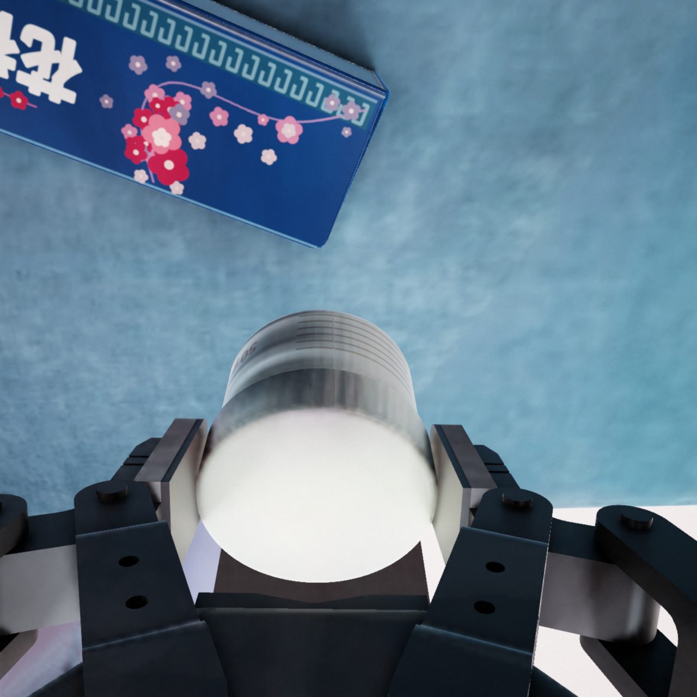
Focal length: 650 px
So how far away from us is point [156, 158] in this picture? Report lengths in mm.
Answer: The distance between the lens and point [156, 158] is 194 mm.
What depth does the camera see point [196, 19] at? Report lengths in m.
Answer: The camera is separated from point [196, 19] by 0.176 m.
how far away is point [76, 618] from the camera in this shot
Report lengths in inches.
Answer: Seen from the camera, point [76, 618] lies at a depth of 4.2 in.
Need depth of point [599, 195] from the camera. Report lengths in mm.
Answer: Measured from the camera, point [599, 195] is 245 mm away.
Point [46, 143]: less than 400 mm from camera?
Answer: yes
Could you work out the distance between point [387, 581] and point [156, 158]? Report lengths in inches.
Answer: distance from point [387, 581] to point [156, 158] is roughly 13.0 in
